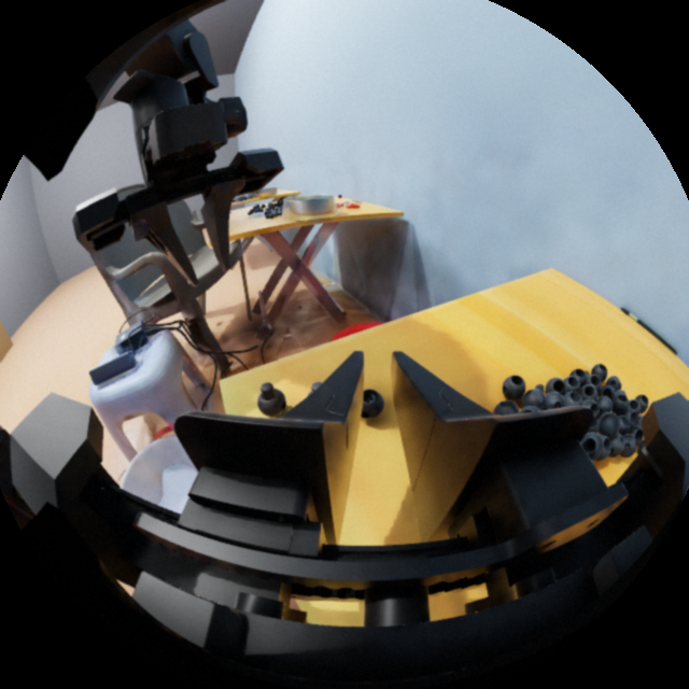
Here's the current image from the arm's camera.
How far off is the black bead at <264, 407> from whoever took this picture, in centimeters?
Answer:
around 14.0 centimeters
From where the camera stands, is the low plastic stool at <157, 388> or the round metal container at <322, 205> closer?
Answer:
the low plastic stool
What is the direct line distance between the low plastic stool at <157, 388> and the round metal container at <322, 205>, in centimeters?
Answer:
around 60.8 centimeters
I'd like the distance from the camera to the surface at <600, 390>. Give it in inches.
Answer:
around 5.4 inches
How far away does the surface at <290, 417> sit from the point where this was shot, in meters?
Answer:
around 0.058 meters
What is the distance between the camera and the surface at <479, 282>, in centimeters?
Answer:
around 59.2 centimeters
